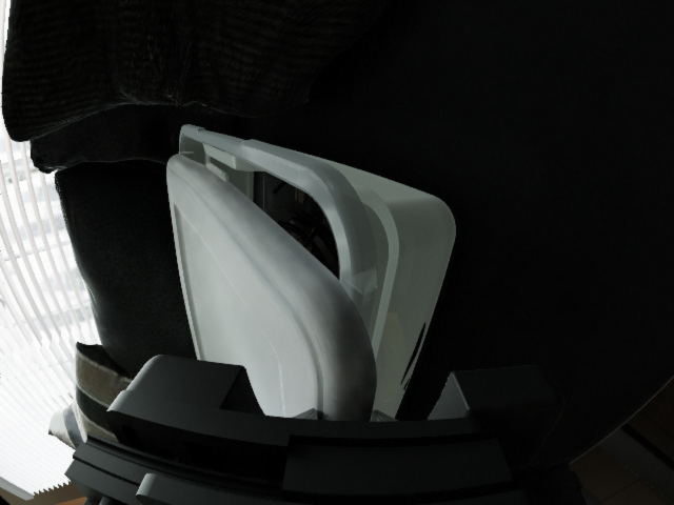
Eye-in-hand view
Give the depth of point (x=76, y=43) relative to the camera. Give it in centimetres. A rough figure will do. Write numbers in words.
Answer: Nineteen centimetres
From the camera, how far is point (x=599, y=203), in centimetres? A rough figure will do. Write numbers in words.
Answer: Fifteen centimetres
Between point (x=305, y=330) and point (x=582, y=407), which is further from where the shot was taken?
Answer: Point (x=582, y=407)
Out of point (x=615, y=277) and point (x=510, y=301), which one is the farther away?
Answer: Point (x=510, y=301)
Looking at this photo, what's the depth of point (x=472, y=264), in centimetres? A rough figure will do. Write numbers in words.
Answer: Twenty-four centimetres
